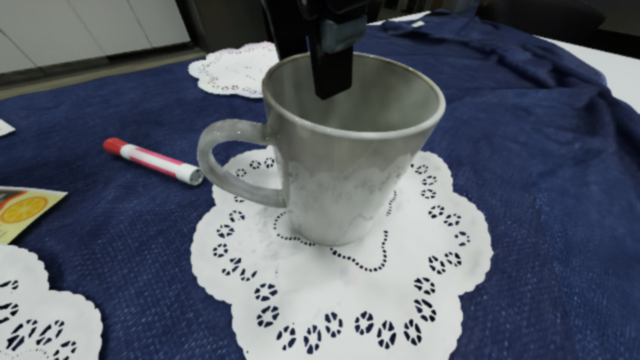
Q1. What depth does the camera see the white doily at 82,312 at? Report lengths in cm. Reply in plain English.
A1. It's roughly 12.9 cm from the lens.

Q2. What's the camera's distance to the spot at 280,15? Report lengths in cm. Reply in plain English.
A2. 11.9 cm.

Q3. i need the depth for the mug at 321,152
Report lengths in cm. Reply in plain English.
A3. Roughly 8.0 cm from the viewpoint.

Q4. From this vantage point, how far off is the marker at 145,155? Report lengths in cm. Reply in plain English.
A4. 20.0 cm from the camera.

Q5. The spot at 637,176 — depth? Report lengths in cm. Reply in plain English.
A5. I'd say 25.1 cm.

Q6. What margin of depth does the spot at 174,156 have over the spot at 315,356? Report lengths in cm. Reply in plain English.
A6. 10.6 cm more distance.

